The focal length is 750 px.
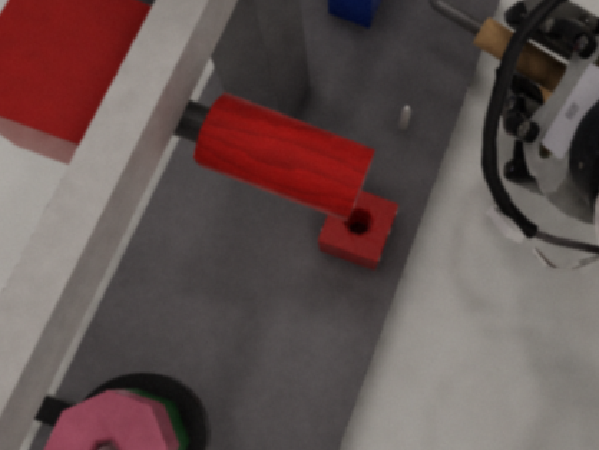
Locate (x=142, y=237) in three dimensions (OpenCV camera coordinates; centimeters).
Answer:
(-7.9, 0.5, 41.5)

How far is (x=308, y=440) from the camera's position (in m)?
0.389

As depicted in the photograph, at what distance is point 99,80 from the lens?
0.193 m

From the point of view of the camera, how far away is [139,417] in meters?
0.290

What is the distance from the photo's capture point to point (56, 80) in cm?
19.3

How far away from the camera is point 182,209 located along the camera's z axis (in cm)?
41.7

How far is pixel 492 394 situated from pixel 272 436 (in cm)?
11.6

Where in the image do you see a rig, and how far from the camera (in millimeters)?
(171, 320), 406 millimeters

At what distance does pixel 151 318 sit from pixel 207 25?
9.36 inches

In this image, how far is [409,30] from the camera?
43.1 centimetres

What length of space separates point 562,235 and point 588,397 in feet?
0.294

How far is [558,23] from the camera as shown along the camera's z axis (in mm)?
313

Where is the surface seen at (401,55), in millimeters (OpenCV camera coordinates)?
(60, -100, 428)

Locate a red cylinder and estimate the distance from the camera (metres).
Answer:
(278,154), 0.198 metres

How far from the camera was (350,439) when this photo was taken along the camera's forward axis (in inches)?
15.67
